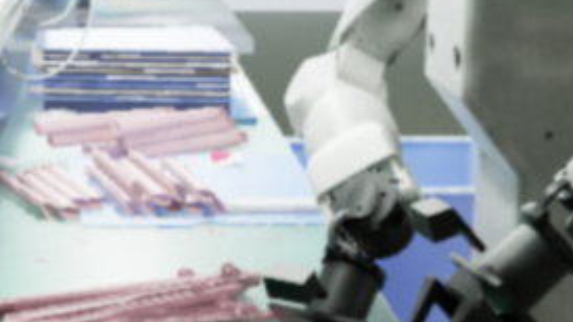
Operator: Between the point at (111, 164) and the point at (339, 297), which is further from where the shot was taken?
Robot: The point at (111, 164).
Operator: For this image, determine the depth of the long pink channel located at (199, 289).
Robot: Approx. 1.65m.
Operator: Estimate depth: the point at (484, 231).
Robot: Approx. 1.58m.
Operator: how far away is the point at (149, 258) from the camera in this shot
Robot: Approx. 1.92m.
